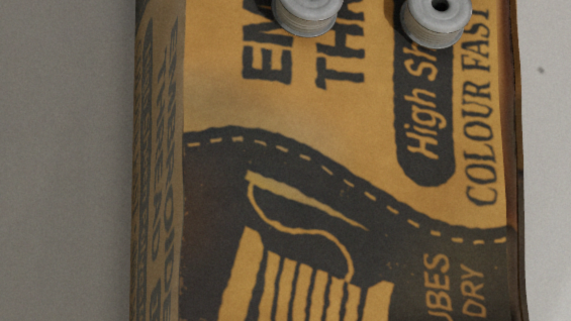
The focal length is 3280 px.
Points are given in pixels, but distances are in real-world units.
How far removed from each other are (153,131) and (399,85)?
9.5cm

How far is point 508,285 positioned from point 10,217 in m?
0.188

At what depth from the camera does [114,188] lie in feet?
3.739

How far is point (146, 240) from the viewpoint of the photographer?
1096mm

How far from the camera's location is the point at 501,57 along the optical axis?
3.543ft

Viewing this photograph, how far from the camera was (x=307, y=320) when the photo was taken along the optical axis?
3.323 feet

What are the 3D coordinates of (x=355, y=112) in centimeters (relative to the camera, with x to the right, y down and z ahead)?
(2.2, -1.5, 105.4)

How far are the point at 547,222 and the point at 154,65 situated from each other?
154 mm

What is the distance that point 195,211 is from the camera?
3.357ft

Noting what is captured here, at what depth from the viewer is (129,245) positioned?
113.0 centimetres

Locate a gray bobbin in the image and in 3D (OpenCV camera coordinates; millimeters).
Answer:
(437,8), at (50, -50, 1075)

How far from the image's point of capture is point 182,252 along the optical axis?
101.5 centimetres

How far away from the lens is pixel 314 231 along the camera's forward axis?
1.029 m

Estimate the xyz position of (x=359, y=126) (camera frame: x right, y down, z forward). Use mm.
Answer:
(24, -11, 1052)

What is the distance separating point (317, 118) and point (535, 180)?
0.146 m
